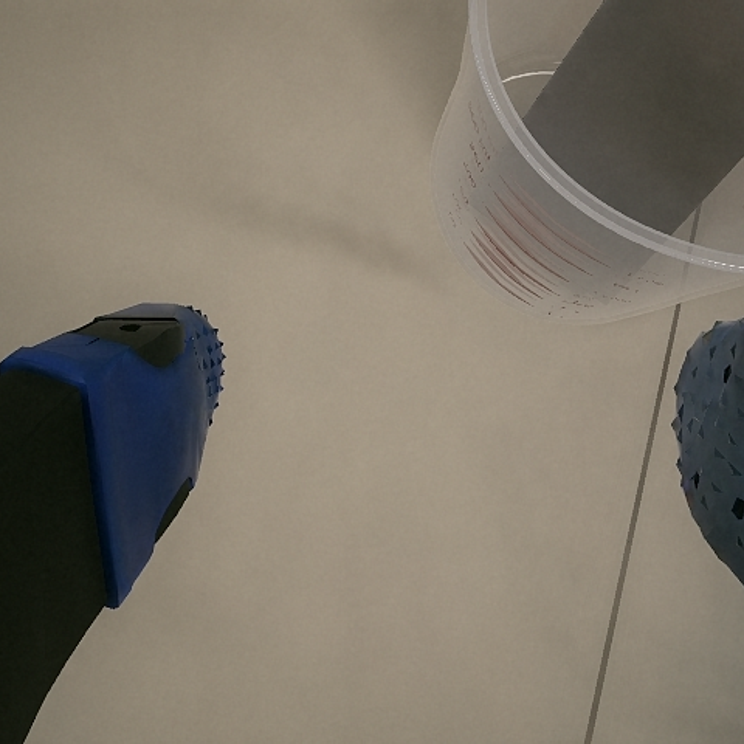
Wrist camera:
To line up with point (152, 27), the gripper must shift left.
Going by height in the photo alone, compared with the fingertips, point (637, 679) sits lower.
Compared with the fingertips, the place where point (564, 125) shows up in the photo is higher.
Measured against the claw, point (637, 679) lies right.
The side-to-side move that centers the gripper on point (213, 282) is 2 inches to the left.
